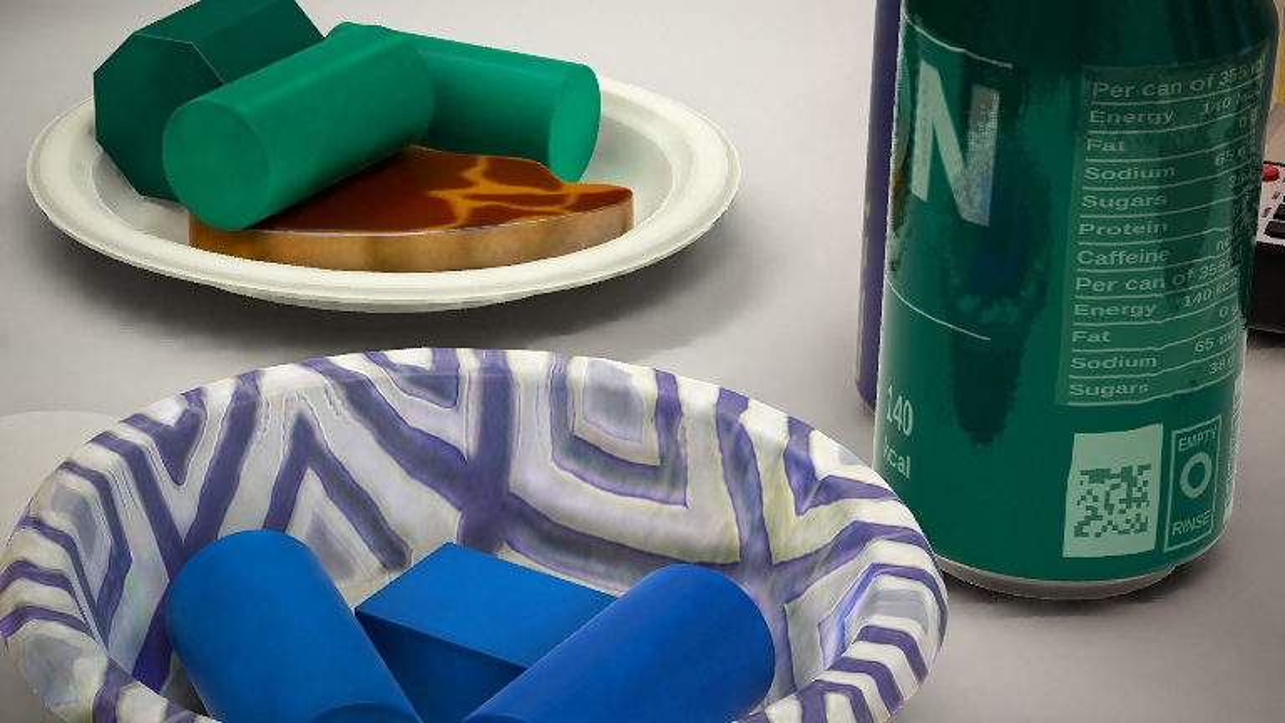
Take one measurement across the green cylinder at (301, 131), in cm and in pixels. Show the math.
Physical size: about 2.8 cm
Edge pixels: (268, 65), (328, 185)
Size in pixels = sqrt((328 - 268)^2 + (185 - 65)^2) = 134 px
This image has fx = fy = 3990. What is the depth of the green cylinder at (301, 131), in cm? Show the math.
Distance from the camera = focal length * physical size / size in pixels = 3990 * 2.8 / 134 = 83.4 cm
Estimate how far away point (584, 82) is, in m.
0.881
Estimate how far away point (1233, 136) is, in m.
0.682
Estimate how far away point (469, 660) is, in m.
0.649
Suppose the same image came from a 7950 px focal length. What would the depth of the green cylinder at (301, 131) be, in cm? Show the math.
Distance from the camera = focal length * physical size / size in pixels = 7950 * 2.8 / 134 = 166.1 cm
